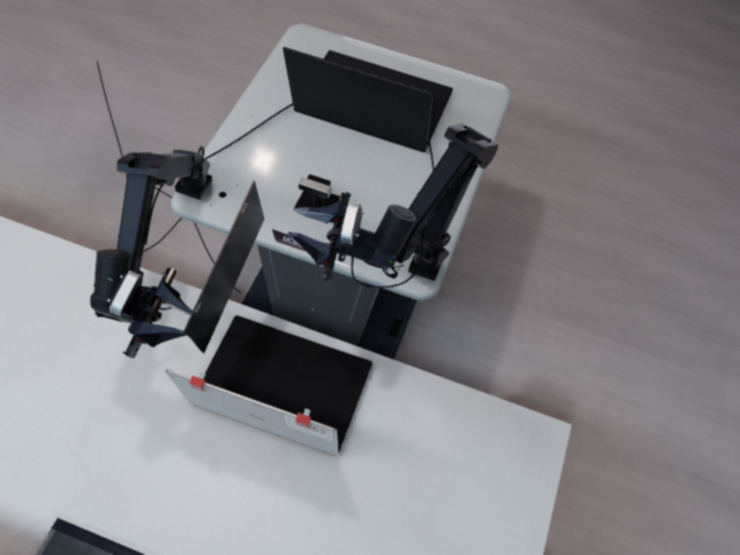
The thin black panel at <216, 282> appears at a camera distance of 134 centimeters.
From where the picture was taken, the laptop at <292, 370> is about 159 centimeters away.
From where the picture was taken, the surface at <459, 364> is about 249 centimeters away.
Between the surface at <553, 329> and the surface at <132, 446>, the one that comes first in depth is the surface at <132, 446>.
